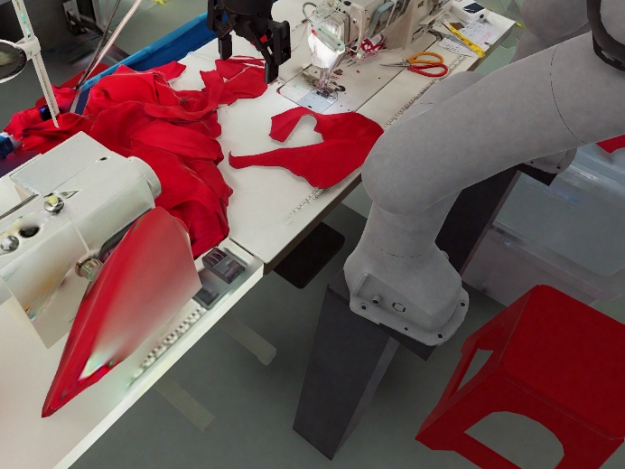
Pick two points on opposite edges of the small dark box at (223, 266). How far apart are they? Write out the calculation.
True size ≈ 6.8 cm
Endpoints: (206, 254), (237, 276)
Size in pixels = √((237 − 206)² + (276 − 254)²) = 38 px
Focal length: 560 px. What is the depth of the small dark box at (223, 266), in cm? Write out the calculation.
Distance = focal length × true size / size in pixels = 560 × 6.8 / 38 = 100.2 cm
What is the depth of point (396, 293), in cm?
90.5
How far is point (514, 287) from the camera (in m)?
1.824
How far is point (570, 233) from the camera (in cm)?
155.6
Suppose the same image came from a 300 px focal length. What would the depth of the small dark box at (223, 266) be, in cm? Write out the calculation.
Distance = focal length × true size / size in pixels = 300 × 6.8 / 38 = 53.7 cm
